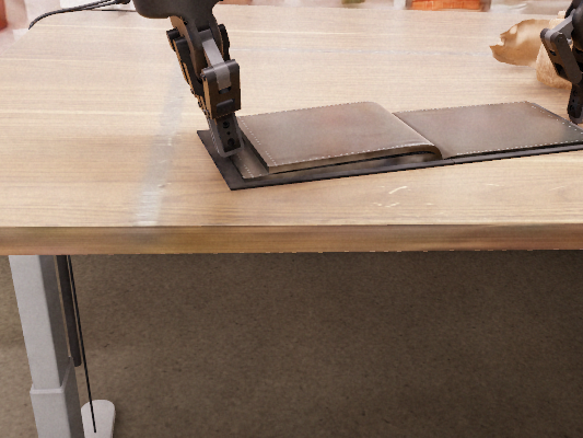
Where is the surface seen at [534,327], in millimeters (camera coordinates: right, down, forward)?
(659, 295, 1796)

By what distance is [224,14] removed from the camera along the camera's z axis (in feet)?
3.437

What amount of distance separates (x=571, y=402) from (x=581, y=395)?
4.0 centimetres

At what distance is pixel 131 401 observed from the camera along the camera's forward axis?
1.499 metres

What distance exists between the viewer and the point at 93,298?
1.827 m

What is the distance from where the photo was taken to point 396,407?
1515 millimetres

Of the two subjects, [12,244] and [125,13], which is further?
[125,13]

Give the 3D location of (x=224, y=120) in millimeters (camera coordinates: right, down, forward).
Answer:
(-53, -78, 530)

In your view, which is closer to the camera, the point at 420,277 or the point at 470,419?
the point at 470,419

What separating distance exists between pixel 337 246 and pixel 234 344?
4.087 ft

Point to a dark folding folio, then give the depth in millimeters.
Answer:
(312,158), 538 millimeters

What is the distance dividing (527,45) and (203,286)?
127.0 cm

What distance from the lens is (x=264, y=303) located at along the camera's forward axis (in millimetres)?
1839

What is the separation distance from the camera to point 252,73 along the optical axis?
2.567 ft

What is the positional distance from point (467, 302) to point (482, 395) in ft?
1.225

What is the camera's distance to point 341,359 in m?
1.651

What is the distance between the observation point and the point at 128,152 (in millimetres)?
569

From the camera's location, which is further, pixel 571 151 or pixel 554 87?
pixel 554 87
